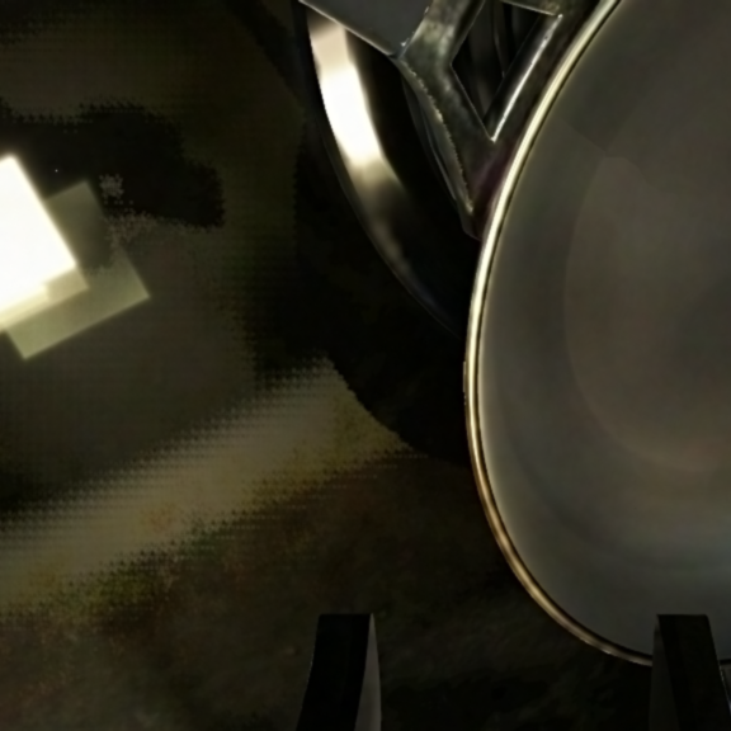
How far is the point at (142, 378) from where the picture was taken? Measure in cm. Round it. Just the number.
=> 23
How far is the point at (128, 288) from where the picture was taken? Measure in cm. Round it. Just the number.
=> 22
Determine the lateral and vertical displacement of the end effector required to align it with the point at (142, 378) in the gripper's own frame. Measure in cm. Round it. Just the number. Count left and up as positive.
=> [8, 0]
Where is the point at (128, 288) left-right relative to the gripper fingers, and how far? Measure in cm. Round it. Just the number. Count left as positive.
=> 8
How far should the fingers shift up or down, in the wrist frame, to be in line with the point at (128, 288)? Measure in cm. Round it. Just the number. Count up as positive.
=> 2
